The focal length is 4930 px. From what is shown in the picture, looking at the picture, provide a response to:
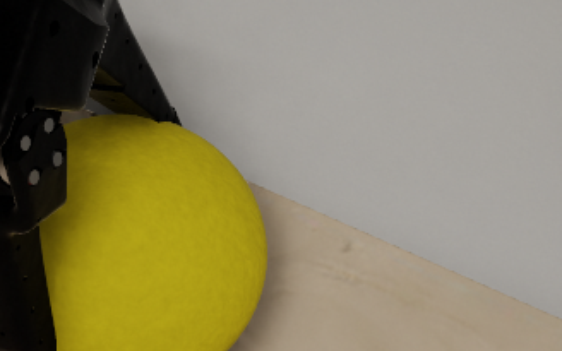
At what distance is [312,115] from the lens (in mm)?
1352

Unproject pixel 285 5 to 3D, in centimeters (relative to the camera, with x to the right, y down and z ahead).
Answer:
(0.1, -4.7, 136.3)

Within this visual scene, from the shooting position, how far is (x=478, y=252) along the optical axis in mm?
1340

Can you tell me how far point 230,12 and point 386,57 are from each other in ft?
0.15

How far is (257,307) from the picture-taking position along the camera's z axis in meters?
1.32

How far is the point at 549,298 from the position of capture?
133.6 cm

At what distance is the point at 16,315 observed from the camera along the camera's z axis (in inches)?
50.09

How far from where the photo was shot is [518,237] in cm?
134.2

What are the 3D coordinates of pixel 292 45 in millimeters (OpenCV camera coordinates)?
(3, -36, 1359)

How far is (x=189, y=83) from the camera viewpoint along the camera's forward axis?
4.441 ft

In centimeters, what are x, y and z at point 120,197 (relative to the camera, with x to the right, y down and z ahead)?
(-4.2, 0.6, 128.7)

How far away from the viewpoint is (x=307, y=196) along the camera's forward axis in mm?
1343

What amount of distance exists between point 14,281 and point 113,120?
0.06 metres

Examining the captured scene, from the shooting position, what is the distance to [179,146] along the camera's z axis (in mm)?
1303
